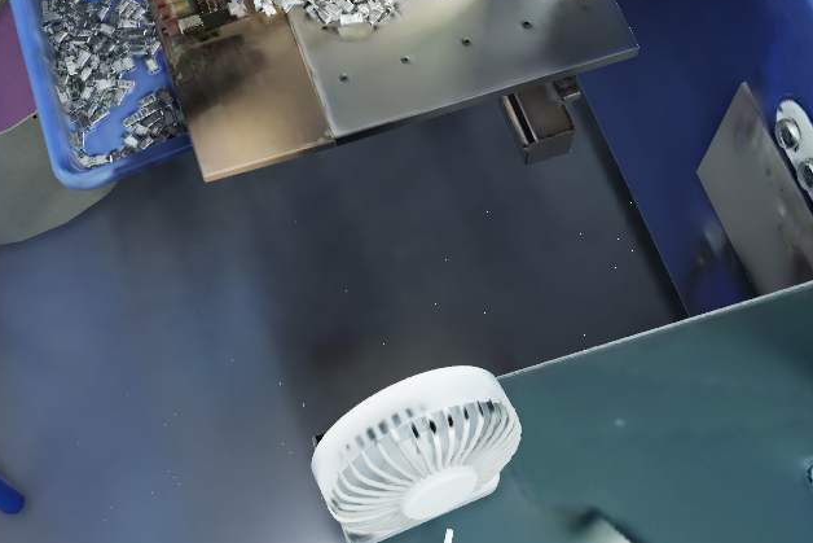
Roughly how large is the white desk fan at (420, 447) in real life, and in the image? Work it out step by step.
Real size ≈ 13.0 cm
Endpoints: (321, 491), (512, 408)
Apparent size = sqrt((512 - 321)^2 + (491 - 408)^2) = 208 px
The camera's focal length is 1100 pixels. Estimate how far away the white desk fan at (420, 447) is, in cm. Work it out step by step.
Distance from the camera = focal length * real size / apparent size = 1100 * 13.0 / 208 = 68.8 cm
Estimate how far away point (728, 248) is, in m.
1.279
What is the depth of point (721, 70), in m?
1.166
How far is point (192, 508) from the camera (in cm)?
150.8
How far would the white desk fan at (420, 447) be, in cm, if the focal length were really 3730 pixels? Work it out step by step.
Distance from the camera = focal length * real size / apparent size = 3730 * 13.0 / 208 = 233.1 cm
